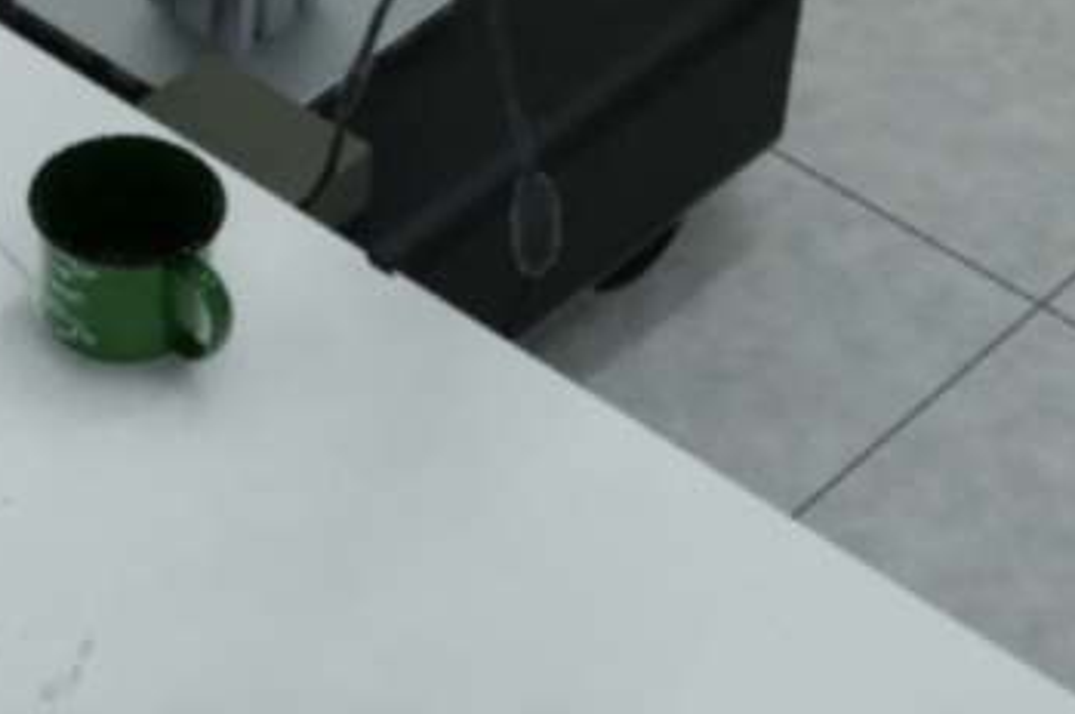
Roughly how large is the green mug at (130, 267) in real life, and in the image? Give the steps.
Physical span: about 11.5 cm
Edges: (123, 135), (136, 365)
Span in pixels = sqrt((136 - 123)^2 + (365 - 135)^2) = 230 px
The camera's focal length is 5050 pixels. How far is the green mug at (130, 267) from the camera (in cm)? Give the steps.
Depth = focal length * physical span / span in pixels = 5050 * 11.5 / 230 = 252.5 cm
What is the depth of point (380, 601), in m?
2.356
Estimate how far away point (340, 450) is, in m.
2.434
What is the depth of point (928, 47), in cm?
355.9
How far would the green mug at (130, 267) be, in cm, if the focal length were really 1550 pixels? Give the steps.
Depth = focal length * physical span / span in pixels = 1550 * 11.5 / 230 = 77.5 cm
